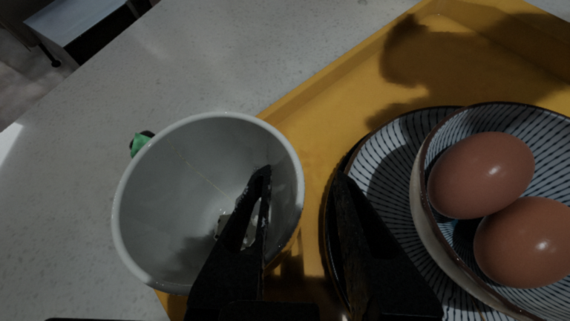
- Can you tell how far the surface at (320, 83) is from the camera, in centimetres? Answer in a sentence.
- The distance from the camera to the surface at (320, 83) is 26.1 cm.
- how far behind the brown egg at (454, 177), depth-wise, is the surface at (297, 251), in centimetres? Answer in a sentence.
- The camera's distance to the surface at (297, 251) is greater than its distance to the brown egg at (454, 177) by 5.8 cm.
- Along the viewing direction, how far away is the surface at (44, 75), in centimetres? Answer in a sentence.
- The distance from the camera to the surface at (44, 75) is 147.8 cm.
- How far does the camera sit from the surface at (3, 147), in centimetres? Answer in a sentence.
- From the lens, the surface at (3, 147) is about 26.0 cm away.
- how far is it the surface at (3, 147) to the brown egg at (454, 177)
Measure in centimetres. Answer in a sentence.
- The distance from the surface at (3, 147) to the brown egg at (454, 177) is 39.0 cm.
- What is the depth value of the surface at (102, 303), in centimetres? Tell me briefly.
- The depth of the surface at (102, 303) is 19.5 cm.
